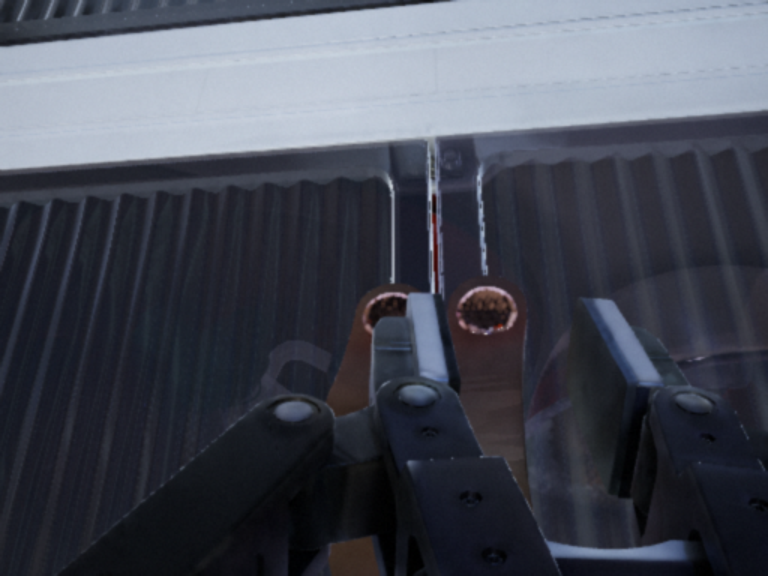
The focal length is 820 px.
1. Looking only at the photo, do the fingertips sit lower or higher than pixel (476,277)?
Lower.
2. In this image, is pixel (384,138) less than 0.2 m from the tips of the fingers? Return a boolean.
True
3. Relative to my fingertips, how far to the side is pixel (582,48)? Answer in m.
Right 0.044 m.
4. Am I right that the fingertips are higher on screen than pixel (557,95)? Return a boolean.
False.
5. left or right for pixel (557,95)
Right.
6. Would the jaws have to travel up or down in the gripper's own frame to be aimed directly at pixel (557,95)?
Up.
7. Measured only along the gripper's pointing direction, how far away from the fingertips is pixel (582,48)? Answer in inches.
4.7 in.
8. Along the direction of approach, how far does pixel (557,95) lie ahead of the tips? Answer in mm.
106 mm.
